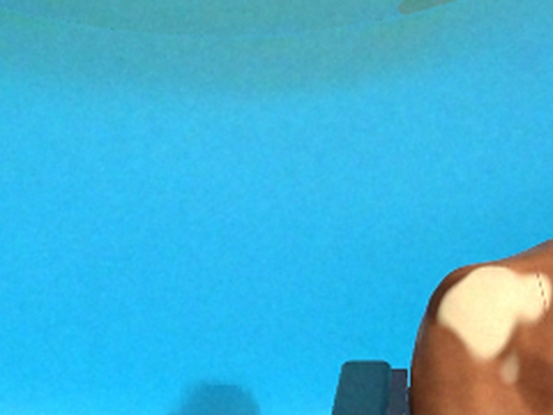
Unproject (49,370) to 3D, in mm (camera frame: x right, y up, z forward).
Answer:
(-35, -25, 265)

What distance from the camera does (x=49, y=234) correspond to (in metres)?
0.283

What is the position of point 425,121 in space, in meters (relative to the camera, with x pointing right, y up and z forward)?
(0.026, 0.015, 0.300)

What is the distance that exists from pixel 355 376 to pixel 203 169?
104 millimetres

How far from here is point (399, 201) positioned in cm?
28.9

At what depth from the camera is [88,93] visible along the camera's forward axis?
30.6cm

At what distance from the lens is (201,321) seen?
0.275 meters

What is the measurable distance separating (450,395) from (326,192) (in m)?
0.108

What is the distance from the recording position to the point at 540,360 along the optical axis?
0.185 m

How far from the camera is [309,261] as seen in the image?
0.927 ft

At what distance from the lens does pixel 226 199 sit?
0.292 metres

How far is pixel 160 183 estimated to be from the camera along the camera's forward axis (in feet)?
0.965

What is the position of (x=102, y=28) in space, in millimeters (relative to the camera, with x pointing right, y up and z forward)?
(-32, 33, 318)

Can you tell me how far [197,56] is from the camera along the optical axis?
12.42 inches

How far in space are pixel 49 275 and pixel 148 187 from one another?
2.6 cm
